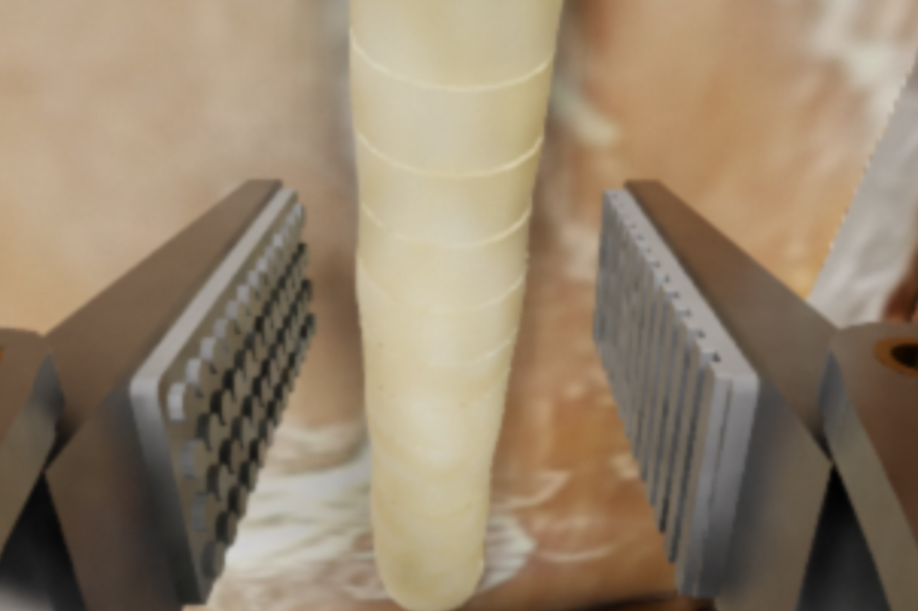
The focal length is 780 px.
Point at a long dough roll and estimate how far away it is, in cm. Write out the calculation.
Location: (445, 329)
Endpoints: (358, 302), (516, 322)
Size in the image = sqrt((516 - 358)**2 + (322 - 302)**2) = 159 px
True size ~ 2.3 cm
Depth = focal length * true size / size in the image = 780 * 2.3 / 159 = 11.3 cm
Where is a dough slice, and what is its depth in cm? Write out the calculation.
Location: (466, 378)
Endpoints: (368, 367), (510, 364)
Size in the image = sqrt((510 - 368)**2 + (367 - 364)**2) = 142 px
True size ~ 2.2 cm
Depth = focal length * true size / size in the image = 780 * 2.2 / 142 = 12.1 cm
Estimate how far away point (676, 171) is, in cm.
12.4
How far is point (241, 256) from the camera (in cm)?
8.0
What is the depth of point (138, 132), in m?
0.110
